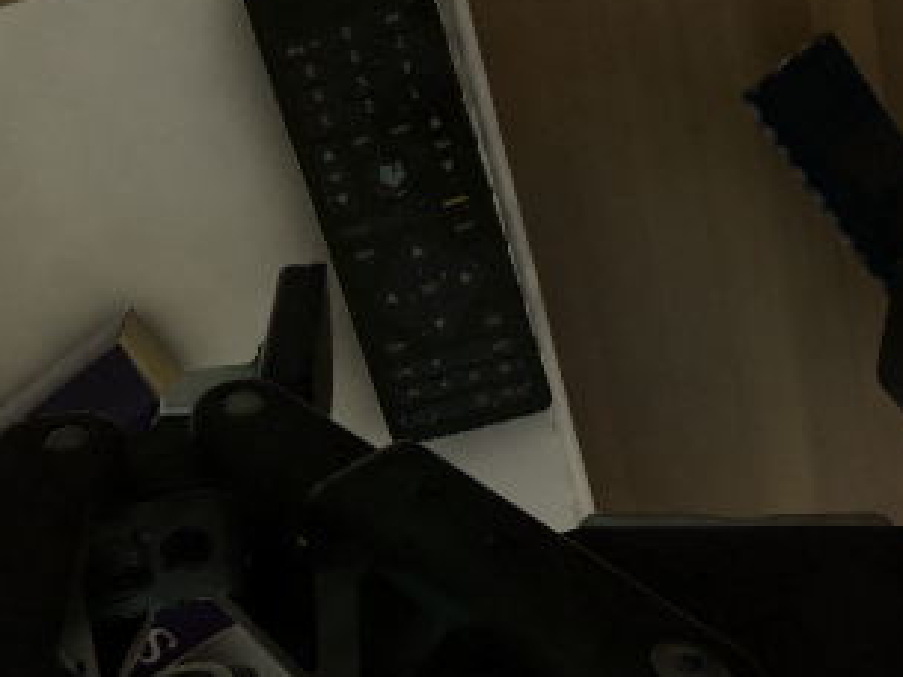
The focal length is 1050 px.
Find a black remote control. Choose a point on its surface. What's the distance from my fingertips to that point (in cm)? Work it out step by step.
Where the fingertips would meet: pixel (592, 282), depth ≈ 17.3 cm
Black remote control: pixel (423, 363), depth ≈ 33.4 cm
Forward = object depth - fingertip depth = 33.4 - 17.3 = 16.1 cm
Right of the fingertips ≈ -2.0 cm
Down from the fingertips ≈ 2.5 cm
Distance = √(forward² + right² + down²) = √(16.1² + (-2.0)² + 2.5²) = 16.4 cm
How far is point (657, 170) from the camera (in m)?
0.956
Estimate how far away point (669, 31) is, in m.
0.923
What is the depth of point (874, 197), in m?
0.813
